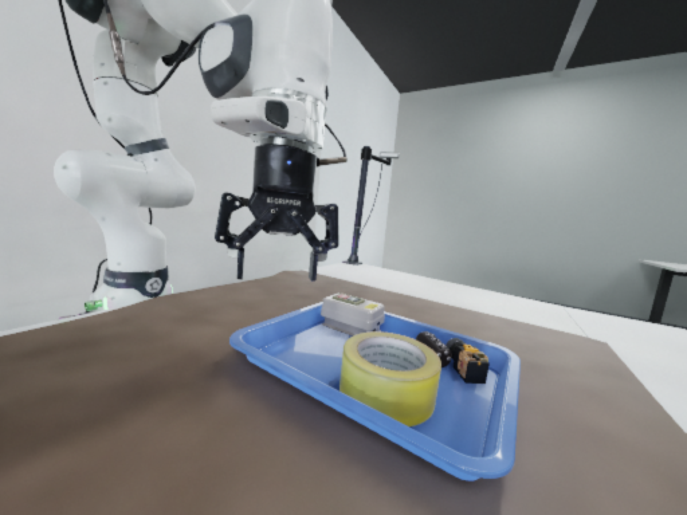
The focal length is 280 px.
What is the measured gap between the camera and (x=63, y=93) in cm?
81.3

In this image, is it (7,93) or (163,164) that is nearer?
(163,164)

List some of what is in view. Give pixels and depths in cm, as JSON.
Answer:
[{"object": "grey switch box", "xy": [371, 318], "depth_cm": 44.9}]

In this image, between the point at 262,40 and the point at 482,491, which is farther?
the point at 262,40

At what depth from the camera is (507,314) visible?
70.6 centimetres

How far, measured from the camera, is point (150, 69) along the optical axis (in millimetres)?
593

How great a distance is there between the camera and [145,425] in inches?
10.27

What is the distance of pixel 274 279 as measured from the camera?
802mm

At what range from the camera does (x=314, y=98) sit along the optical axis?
306 millimetres

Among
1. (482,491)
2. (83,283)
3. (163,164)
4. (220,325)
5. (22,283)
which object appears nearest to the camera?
(482,491)

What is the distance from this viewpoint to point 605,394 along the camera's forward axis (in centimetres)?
37.3

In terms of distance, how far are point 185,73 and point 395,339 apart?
1.313 meters

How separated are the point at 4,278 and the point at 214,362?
87.4 centimetres

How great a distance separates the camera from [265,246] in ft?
5.244

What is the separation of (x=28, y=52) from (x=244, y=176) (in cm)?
76.0

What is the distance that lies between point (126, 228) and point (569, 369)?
2.817 feet

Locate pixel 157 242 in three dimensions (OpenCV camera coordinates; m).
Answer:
(-0.424, -0.035, 0.630)

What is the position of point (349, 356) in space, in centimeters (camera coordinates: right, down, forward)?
(0.7, 10.7, 30.0)
